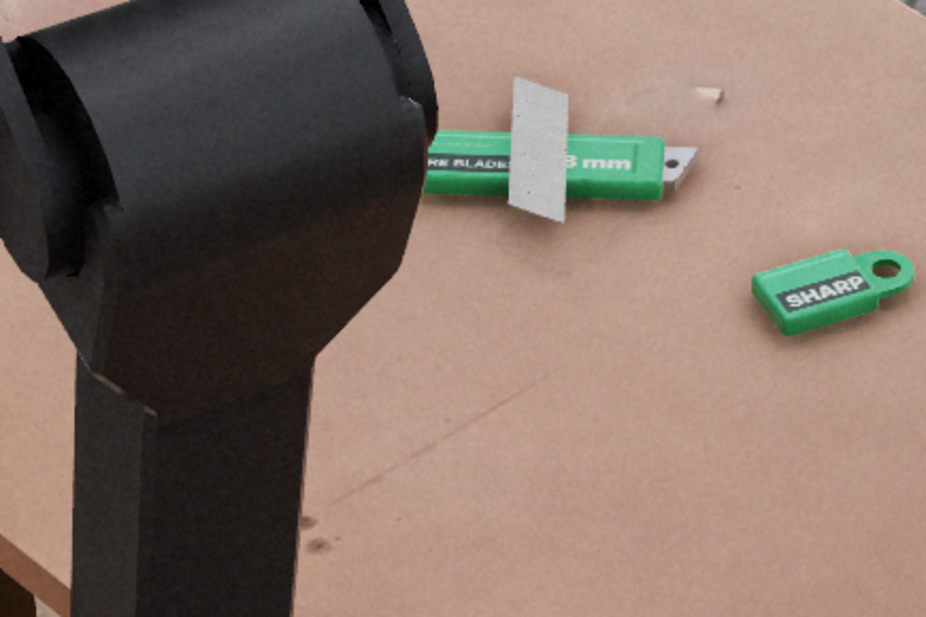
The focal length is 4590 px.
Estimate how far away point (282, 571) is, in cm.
98.8
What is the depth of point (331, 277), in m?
0.904
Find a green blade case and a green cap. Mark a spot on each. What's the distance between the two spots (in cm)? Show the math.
Green blade case: at (590, 162), depth ≈ 148.6 cm
Green cap: at (816, 298), depth ≈ 143.4 cm
Difference in the image plane ≈ 8.5 cm
Depth difference = 148.6 − 143.4 = 5.2 cm
Distance = √(difference in the image plane² + depth difference²) = √(8.5² + 5.2²) = 10.0 cm
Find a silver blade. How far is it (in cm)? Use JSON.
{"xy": [541, 143], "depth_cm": 149.0}
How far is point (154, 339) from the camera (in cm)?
88.7
